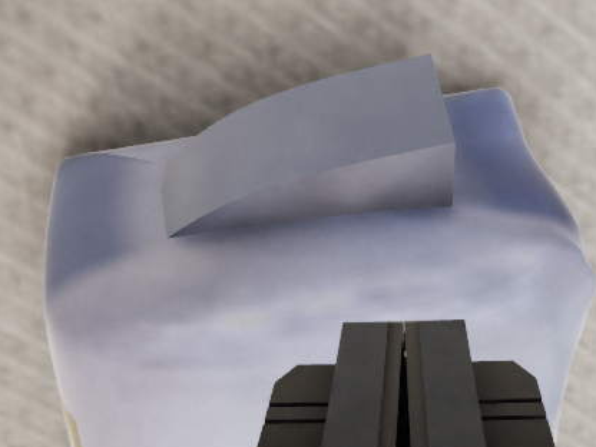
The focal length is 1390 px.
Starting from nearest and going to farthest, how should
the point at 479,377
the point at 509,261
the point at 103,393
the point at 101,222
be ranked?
the point at 479,377
the point at 103,393
the point at 509,261
the point at 101,222

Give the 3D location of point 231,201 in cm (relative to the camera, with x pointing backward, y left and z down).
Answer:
(-24.5, 1.2, -0.4)

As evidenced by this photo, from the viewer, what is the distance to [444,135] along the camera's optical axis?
248 mm

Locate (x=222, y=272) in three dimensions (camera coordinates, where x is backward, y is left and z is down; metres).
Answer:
(-0.232, 0.013, 0.008)

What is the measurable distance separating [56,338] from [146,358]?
0.063ft

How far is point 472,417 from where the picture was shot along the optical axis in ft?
0.42

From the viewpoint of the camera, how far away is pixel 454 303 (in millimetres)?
228

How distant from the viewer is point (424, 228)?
0.25 metres

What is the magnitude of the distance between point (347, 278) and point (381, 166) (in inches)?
0.97

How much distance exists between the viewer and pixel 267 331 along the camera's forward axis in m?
0.22

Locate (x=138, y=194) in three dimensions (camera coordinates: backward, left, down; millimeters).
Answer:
(-272, 31, -6)

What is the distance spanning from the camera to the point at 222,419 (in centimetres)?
21.8

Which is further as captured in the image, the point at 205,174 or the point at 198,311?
the point at 205,174

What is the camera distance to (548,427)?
0.13m

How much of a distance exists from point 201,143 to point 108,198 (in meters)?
0.02

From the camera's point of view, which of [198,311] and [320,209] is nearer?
[198,311]

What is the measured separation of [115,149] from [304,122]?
56 millimetres

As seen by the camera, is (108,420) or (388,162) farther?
(388,162)

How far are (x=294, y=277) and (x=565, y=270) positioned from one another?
47 mm

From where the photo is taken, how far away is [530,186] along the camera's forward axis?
266mm

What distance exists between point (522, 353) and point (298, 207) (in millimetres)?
48

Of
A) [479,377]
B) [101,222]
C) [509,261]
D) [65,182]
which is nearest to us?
[479,377]

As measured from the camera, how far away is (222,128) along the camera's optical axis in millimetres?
275
